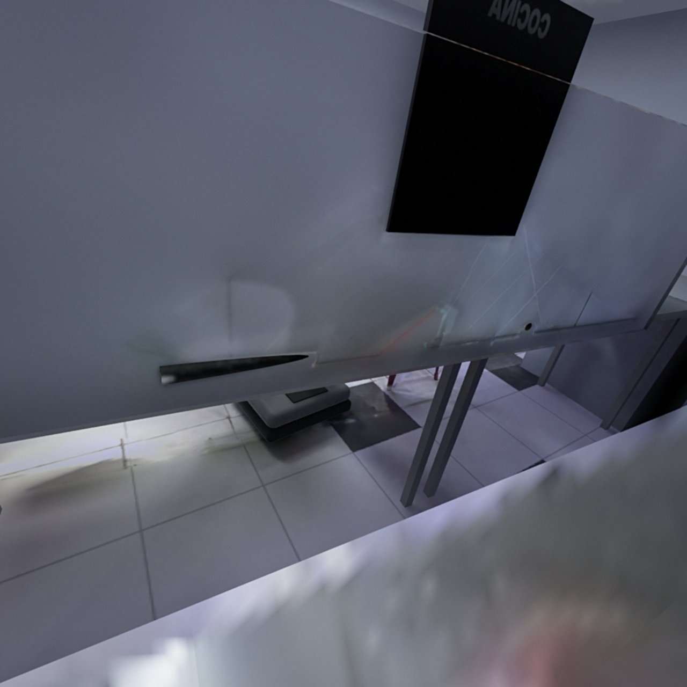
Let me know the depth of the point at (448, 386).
119.4 centimeters
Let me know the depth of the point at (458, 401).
131.8 centimeters
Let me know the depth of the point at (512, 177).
81.1 centimeters
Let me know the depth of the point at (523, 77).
70.1 centimeters
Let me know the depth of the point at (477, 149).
73.4 centimeters
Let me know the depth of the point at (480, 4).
59.9 centimeters
